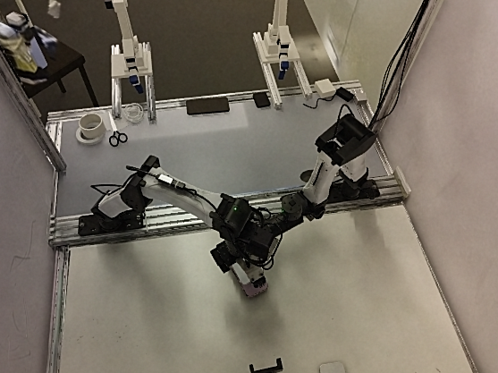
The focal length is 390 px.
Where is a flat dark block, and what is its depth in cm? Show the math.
Position in the image: (215, 107)
Endpoints: (185, 107), (228, 104)
Size in the image = √((228 - 185)² + (107 - 104)²) = 43 px
True size ≈ 16.8 cm
Distance = focal length × true size / size in the image = 390 × 16.8 / 43 = 152.4 cm
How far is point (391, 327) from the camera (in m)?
1.11
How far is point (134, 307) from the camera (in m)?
1.12
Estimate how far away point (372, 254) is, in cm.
122.6
